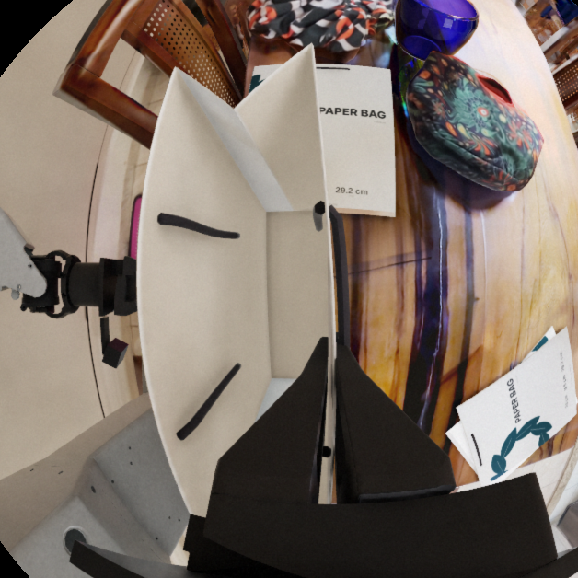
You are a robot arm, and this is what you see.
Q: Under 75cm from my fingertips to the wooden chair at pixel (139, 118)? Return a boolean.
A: True
